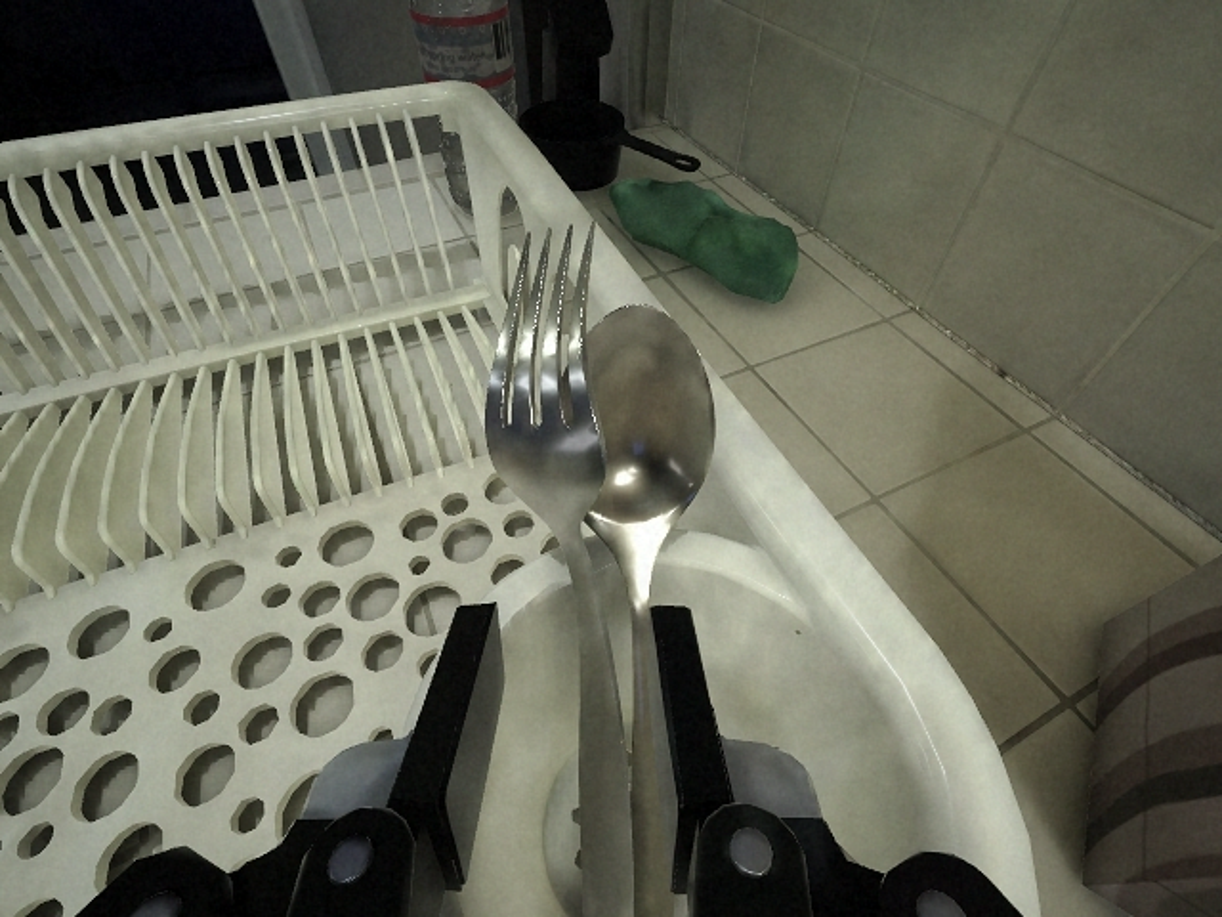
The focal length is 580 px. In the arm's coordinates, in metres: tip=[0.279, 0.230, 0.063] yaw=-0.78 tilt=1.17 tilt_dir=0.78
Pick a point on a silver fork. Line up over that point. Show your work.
Silver fork: at (554, 484)
Where the gripper would land: (584, 730)
Gap right in the image ≈ -0.005 m
Gap up in the image ≈ 0.034 m
Image right, in the arm's axes = (cos(yaw), sin(yaw)) = (cos(-0.78), sin(-0.78)) = (0.711, -0.703)
Image up, in the arm's axes = (-sin(yaw), cos(yaw)) = (0.703, 0.711)
Move = gap right × image right + gap up × image up = -0.005 × (0.711, -0.703) + 0.034 × (0.703, 0.711) = (0.020, 0.028) m
Target = tip + move = (0.279, 0.230) + (0.020, 0.028) = (0.299, 0.258) m
Length of the move = √(0.020² + 0.028²) = 0.034 m
Already lined up (within 0.02 m)? 0.034 ≥ 0.02, so no
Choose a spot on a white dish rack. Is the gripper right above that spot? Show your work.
White dish rack: at (109, 505)
Where the gripper would land: (584, 730)
Gap right in the image ≈ -0.205 m
Gap up in the image ≈ 0.098 m
Image right, in the arm's axes = (cos(yaw), sin(yaw)) = (cos(-0.78), sin(-0.78)) = (0.711, -0.703)
Image up, in the arm's axes = (-sin(yaw), cos(yaw)) = (0.703, 0.711)
Move = gap right × image right + gap up × image up = -0.205 × (0.711, -0.703) + 0.098 × (0.703, 0.711) = (-0.077, 0.214) m
Target = tip + move = (0.279, 0.230) + (-0.077, 0.214) = (0.202, 0.444) m
Length of the move = √((-0.077)² + 0.214²) = 0.227 m
Lined up (within 0.02 m)? 0.227 ≥ 0.02, so no
